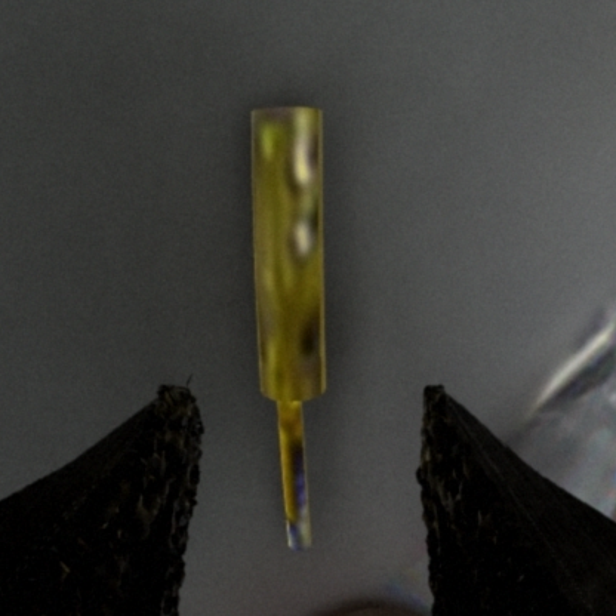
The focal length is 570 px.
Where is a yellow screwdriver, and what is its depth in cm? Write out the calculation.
Position in the image: (295, 264)
Opposite edges: (257, 329), (324, 328)
Apparent size = √((324 - 257)² + (329 - 328)²) = 67 px
Real size ≈ 1.5 cm
Depth = focal length × real size / apparent size = 570 × 1.5 / 67 = 12.8 cm
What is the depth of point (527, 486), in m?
0.06
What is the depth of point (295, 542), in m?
0.14
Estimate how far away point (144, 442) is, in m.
0.07
